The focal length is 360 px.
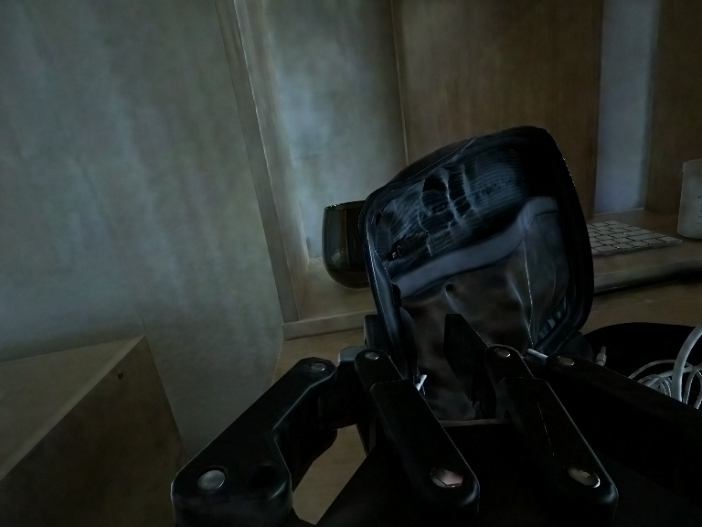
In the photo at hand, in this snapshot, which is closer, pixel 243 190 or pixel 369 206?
pixel 369 206

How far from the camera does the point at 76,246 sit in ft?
2.08

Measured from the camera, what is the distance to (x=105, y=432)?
43.4cm

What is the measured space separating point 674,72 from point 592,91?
0.11 m

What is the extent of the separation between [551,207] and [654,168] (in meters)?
0.47

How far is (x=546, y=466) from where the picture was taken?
0.237ft

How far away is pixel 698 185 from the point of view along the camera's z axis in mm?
434

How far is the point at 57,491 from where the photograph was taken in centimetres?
35.3

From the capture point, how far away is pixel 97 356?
0.51m

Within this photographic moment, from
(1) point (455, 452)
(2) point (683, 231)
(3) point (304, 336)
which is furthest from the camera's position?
(2) point (683, 231)

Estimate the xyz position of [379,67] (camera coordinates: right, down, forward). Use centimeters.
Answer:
(4.6, -31.4, 58.1)

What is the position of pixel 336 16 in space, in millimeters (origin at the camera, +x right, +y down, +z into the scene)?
(-22, -380, 558)

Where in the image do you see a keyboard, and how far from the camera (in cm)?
(630,239), 46.9 cm

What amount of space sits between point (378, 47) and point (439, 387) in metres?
0.56

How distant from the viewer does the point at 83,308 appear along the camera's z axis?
66.4 cm

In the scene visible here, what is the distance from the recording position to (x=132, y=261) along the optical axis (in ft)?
2.12

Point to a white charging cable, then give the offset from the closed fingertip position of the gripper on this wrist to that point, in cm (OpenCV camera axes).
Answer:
(698, 332), offset (11.1, -0.5, -2.6)

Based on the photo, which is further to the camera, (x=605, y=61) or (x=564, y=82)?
(x=605, y=61)

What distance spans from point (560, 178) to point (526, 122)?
12.92 inches
